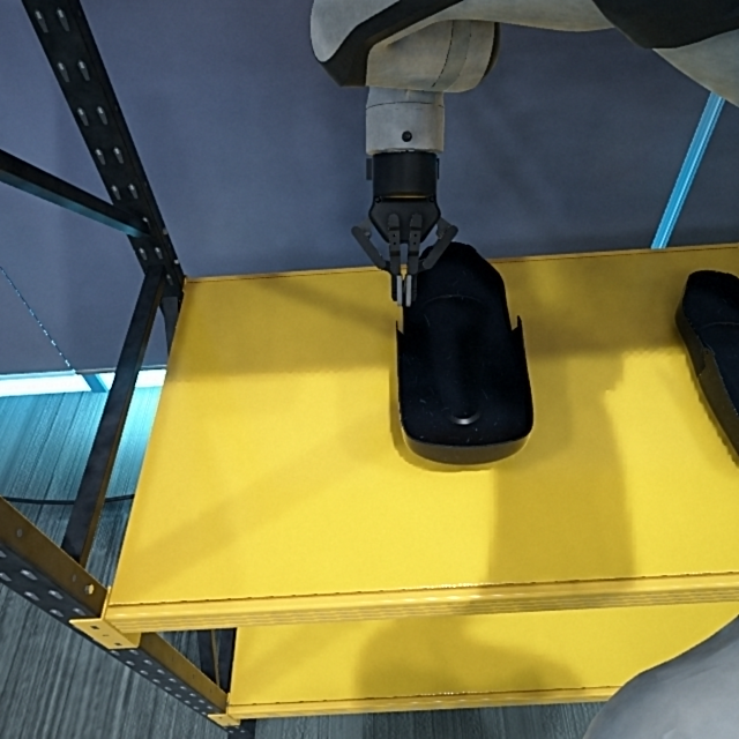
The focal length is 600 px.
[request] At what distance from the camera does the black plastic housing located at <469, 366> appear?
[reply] About 707 millimetres.
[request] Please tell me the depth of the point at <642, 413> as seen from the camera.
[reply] About 715 millimetres.
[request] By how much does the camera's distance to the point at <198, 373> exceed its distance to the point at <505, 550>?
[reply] About 171 millimetres.
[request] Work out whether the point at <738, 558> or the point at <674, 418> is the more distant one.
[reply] The point at <674, 418>.
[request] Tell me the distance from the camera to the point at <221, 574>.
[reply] About 621 millimetres.
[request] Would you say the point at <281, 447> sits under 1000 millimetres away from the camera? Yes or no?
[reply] Yes.
